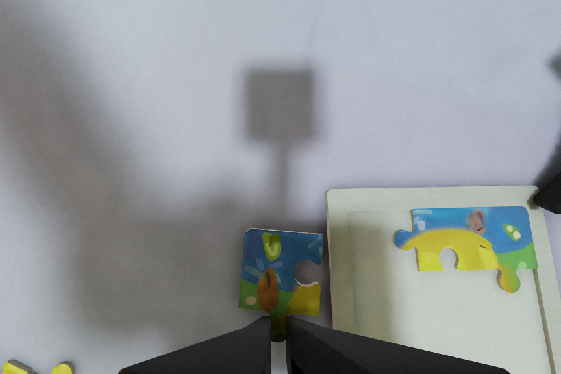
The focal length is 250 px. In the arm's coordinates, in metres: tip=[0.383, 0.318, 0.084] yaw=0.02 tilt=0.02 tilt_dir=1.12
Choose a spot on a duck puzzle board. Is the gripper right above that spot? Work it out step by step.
Duck puzzle board: pixel (515, 337)
Spot straight below the gripper: (272, 304)
Offset right in the image ≈ 0.113 m
Offset up in the image ≈ -0.013 m
Image right, in the arm's axes = (cos(yaw), sin(yaw)) = (cos(0.02), sin(0.02)) = (1.000, 0.020)
Image up, in the arm's axes = (-sin(yaw), cos(yaw)) = (-0.020, 1.000)
Move = offset right * image right + offset up * image up = 0.113 * (1.000, 0.020) + (-0.013) * (-0.020, 1.000) = (0.113, -0.011) m
Target = tip + move = (0.383, 0.318) + (0.113, -0.011) = (0.496, 0.307) m
Length of the move = sqrt(0.113^2 + (-0.011)^2) = 0.114 m
Lined up (within 0.02 m)? 0.114 >= 0.02, so no
